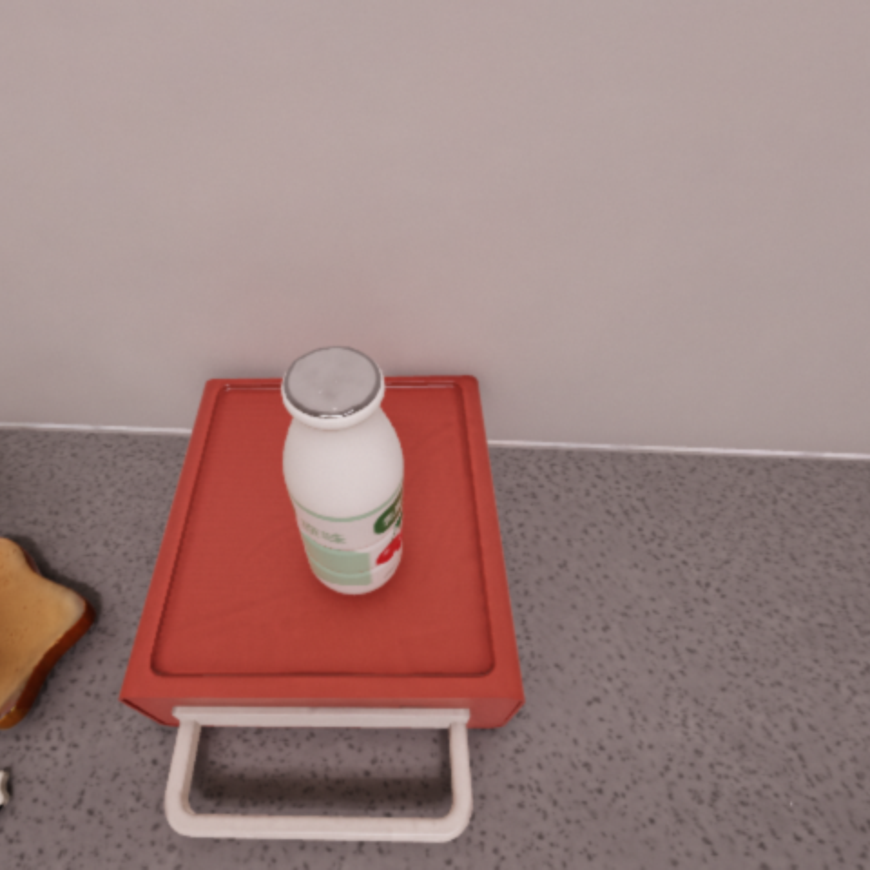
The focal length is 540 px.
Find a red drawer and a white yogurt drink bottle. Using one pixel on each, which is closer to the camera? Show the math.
Red drawer: pixel (234, 530), depth ≈ 31.4 cm
White yogurt drink bottle: pixel (321, 448), depth ≈ 19.7 cm
Depths: 19.7 < 31.4
Answer: white yogurt drink bottle
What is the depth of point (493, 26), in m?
0.221
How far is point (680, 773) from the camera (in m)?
0.298
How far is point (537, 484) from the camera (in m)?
0.414
